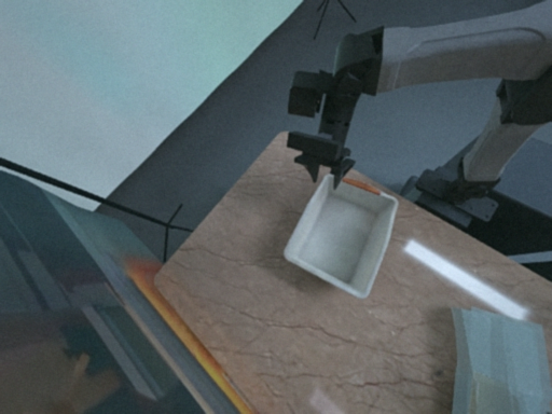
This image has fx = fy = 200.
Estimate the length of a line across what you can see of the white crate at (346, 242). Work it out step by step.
Physical size ≈ 20.1 cm
Edges: (304, 211), (384, 251)
Size in the image = √((384 − 304)² + (251 − 211)²) = 89 px
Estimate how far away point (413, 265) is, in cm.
55.6
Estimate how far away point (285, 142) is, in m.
0.750
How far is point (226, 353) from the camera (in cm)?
55.3
